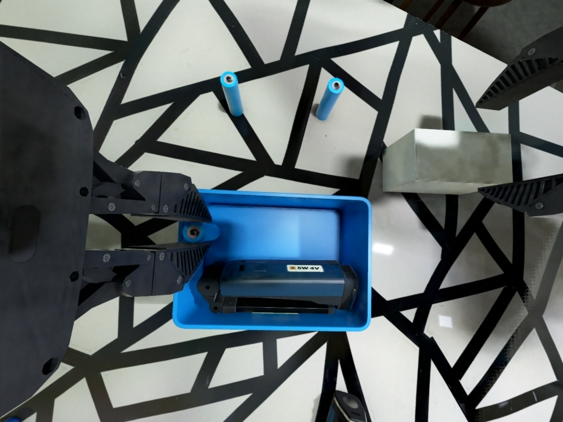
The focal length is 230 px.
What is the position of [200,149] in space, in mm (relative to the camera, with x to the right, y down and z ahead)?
(-109, -83, 314)

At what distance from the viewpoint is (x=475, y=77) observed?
346 millimetres

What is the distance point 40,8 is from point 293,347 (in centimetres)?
56.4

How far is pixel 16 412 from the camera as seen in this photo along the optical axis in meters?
0.276

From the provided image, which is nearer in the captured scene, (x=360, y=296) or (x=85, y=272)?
(x=85, y=272)

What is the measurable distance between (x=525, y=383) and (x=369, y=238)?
1.075 ft

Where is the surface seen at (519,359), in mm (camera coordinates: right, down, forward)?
(322, 201, 316)

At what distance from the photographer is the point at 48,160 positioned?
0.193 ft

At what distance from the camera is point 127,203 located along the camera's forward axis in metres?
0.105

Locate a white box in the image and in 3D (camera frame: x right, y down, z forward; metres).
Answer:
[417, 155], at (0.147, -0.060, 0.253)

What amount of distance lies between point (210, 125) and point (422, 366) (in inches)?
16.77

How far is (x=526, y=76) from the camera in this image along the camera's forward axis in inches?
7.49

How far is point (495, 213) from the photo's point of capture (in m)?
0.331

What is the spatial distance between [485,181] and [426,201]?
0.077 m

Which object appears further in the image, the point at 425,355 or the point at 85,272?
the point at 425,355

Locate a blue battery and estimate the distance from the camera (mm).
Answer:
(206,230), 208 mm

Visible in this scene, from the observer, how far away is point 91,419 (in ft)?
0.921

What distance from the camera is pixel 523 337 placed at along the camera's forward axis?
319 millimetres

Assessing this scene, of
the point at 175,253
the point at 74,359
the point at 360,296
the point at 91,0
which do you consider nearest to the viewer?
the point at 175,253
